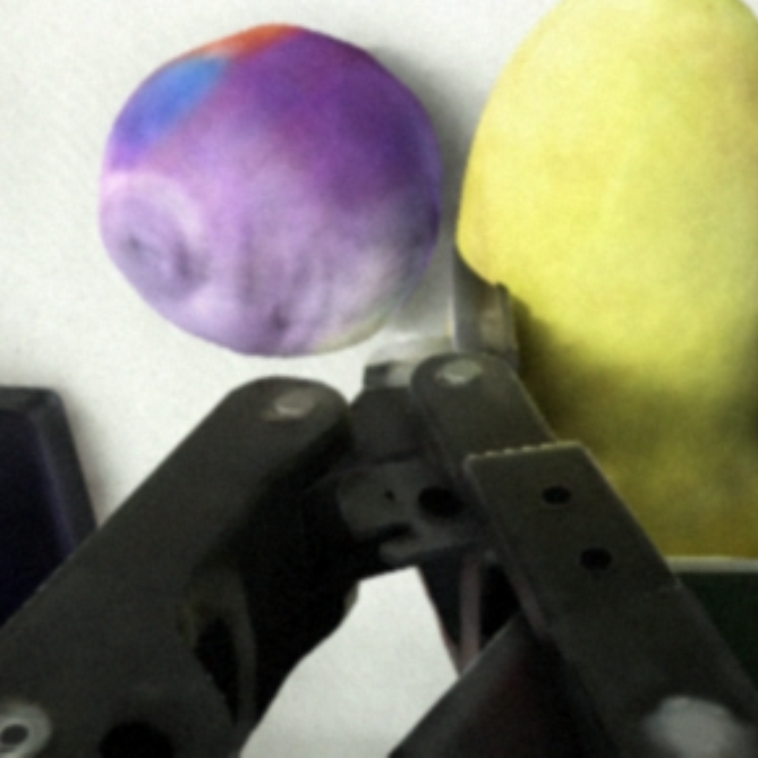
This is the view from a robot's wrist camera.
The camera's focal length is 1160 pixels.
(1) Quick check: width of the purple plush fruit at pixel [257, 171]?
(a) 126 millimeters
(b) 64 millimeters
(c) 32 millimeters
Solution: b
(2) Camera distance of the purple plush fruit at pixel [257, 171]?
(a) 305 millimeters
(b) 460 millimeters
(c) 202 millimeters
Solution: c
